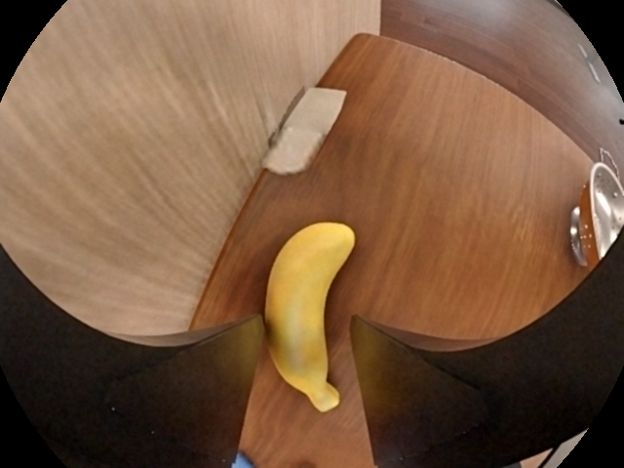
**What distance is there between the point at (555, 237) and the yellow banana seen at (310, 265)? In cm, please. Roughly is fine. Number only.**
18

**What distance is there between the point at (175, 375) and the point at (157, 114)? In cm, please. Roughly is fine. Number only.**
8

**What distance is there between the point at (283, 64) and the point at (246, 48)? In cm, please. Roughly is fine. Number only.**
4

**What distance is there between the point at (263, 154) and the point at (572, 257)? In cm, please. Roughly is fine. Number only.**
25

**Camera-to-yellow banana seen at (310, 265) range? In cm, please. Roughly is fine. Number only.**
10

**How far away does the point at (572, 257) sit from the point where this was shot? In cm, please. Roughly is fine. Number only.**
10

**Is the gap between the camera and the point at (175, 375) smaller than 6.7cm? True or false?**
true

